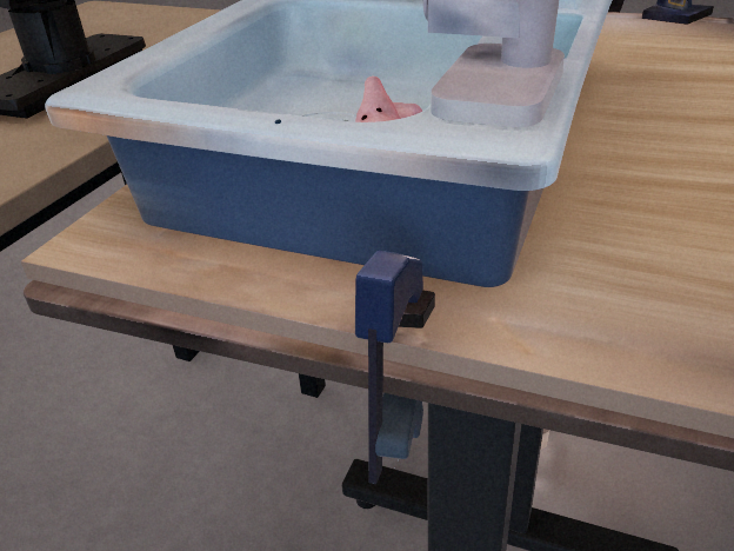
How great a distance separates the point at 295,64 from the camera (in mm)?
538

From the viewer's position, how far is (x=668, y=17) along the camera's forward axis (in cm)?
69.6

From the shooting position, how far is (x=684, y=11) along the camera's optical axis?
69.8 centimetres

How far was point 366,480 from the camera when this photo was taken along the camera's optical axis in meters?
1.021

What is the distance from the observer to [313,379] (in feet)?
4.014

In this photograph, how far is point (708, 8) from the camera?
2.306ft

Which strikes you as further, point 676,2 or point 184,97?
point 676,2

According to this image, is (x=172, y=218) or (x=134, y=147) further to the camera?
(x=172, y=218)

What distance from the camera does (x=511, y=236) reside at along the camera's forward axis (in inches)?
12.74

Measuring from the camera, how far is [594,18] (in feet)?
1.432

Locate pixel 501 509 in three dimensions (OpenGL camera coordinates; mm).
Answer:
(98, -170, -487)

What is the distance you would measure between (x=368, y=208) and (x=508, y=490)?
0.258 metres

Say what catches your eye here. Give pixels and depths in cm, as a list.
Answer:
- blue clamp (672, 7): 70.4 cm

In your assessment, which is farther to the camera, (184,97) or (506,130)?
(184,97)

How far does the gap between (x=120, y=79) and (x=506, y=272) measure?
24.0 centimetres

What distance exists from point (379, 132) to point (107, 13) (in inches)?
31.54

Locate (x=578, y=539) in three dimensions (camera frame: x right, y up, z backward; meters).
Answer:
(0.291, -0.364, -0.921)

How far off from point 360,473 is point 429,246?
2.506ft
